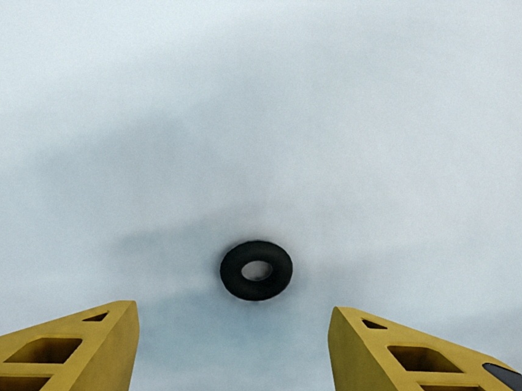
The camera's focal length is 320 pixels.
- Say how far the tool tip is from the black ring at (283, 271).
- around 2.4 cm
- How far left or right should I steer the arm to line up with point (173, 11)?
- left by 1.5 cm
- Tell me whether the hand should shift up or down, as the wrist camera sees it, to point at point (519, 132).
- up
- In the direction the fingers point, how far is point (173, 11) ahead of the jaws?
- around 2.4 cm
- How far does the arm still need to advance before the fingertips are even with point (295, 81)?
- around 2.4 cm
